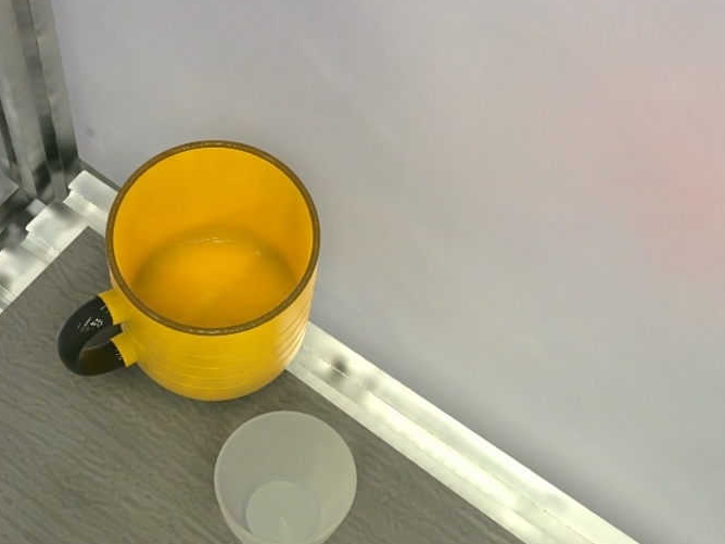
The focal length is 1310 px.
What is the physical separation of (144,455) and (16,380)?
68mm

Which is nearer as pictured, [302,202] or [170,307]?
[302,202]

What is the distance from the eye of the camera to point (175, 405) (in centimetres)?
58.9

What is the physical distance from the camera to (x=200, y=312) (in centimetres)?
60.4

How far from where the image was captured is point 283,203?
571mm

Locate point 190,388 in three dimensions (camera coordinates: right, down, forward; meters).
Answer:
(-0.075, 0.051, 0.572)

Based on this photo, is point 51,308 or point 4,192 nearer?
point 51,308

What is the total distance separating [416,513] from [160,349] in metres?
0.136

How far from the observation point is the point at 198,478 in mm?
575

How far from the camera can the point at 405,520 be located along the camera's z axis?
22.63 inches

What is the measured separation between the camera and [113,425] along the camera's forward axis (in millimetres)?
582

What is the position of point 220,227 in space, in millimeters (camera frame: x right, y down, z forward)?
(-67, -21, 616)

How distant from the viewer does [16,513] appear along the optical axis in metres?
0.560

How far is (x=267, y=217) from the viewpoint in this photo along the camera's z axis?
0.594m

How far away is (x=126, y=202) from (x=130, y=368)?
0.291 ft

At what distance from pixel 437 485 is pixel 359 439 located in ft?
0.134

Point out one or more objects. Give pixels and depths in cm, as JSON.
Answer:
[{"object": "translucent small cup", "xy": [265, 500], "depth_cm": 56.3}, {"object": "yellow mug", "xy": [245, 305], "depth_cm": 60.7}]
